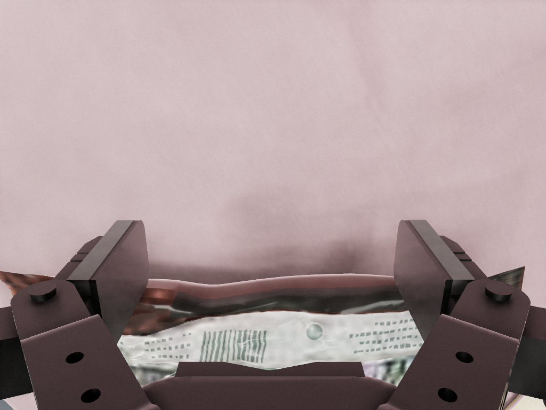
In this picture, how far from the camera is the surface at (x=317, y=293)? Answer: 16.4cm
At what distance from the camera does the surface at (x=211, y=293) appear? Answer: 17.1cm
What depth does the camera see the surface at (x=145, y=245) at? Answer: 13.4cm
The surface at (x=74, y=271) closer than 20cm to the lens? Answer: yes
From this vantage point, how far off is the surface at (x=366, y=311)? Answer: 16.0cm
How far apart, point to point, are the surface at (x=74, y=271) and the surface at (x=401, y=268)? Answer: 8.9cm
